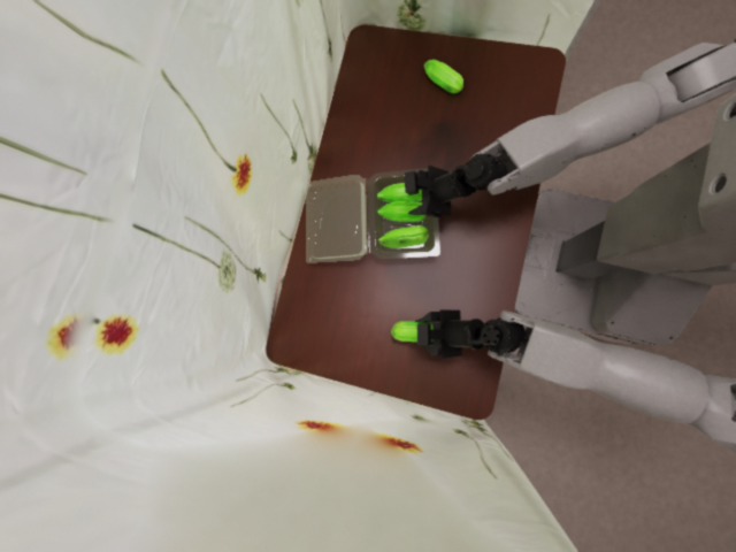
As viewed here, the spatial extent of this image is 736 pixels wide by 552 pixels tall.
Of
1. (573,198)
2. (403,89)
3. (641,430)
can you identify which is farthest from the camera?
(641,430)

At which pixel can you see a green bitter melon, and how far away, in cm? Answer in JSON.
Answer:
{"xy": [395, 237], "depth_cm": 92.7}

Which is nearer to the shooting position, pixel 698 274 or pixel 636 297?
pixel 698 274

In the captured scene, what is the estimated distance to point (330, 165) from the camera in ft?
3.349

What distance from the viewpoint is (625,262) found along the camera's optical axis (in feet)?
3.180

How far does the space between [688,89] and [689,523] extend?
1665 mm

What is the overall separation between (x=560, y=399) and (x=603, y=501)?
1.383 ft

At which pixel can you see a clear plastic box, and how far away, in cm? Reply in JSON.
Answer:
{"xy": [343, 208], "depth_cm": 98.1}

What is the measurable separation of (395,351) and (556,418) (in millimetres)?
1029

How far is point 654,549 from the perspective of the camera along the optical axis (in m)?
1.447

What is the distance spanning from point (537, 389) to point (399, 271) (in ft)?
3.326

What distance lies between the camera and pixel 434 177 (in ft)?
2.674

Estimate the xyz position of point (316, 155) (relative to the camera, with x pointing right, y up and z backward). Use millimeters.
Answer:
(-143, 337, -1029)

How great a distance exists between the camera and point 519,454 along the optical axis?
154.9cm

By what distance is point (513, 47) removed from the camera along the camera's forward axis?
3.258 ft

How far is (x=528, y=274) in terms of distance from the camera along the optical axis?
138.8 centimetres

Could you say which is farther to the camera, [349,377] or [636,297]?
[636,297]

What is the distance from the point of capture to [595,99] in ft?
2.265

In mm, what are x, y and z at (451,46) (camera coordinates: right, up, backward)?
(231, 634, -1016)
